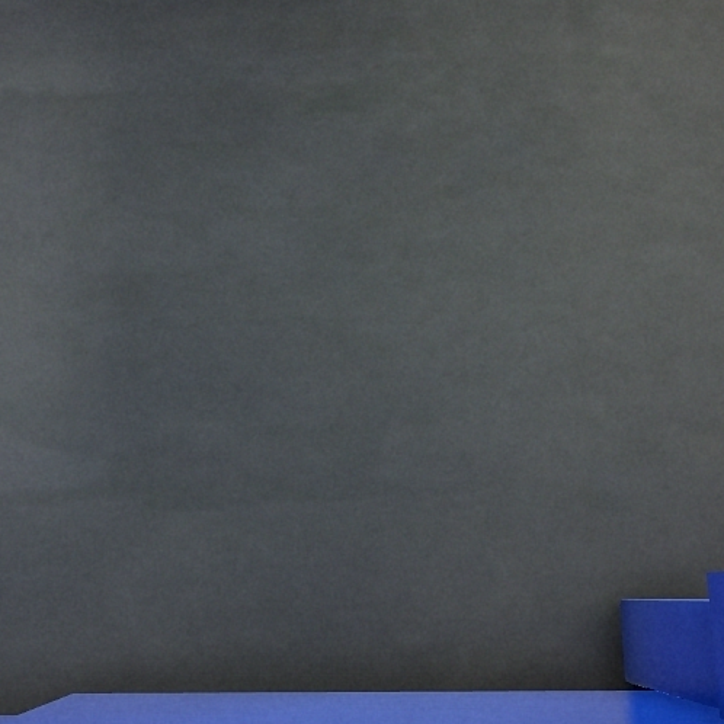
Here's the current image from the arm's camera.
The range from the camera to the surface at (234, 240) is 14.8 cm.
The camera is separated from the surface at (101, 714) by 10.0 cm.
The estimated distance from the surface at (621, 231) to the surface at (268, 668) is 8.4 cm.
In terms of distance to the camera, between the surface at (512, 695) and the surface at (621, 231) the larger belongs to the surface at (621, 231).
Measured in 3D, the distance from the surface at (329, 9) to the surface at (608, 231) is 5.8 cm.
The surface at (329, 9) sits 15.7 cm from the camera.
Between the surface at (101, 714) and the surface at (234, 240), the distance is 7.3 cm.
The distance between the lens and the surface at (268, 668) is 13.4 cm.
